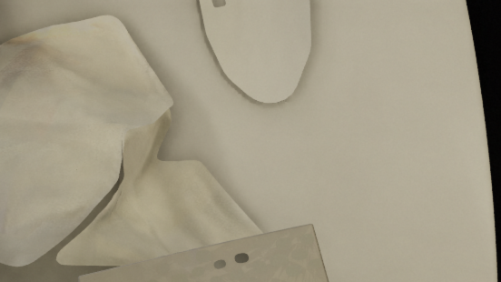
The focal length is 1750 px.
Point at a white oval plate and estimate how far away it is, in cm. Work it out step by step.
Location: (268, 72)
Opposite edges: (214, 51), (310, 51)
Size in the image = 310 - 214 = 96 px
Actual size: about 5.2 cm
Distance = focal length * actual size / size in the image = 1750 * 5.2 / 96 = 94.8 cm
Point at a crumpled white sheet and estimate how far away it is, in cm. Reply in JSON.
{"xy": [57, 75], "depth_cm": 91.1}
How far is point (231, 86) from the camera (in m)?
0.949
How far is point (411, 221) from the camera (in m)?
0.935
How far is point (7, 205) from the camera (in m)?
0.853
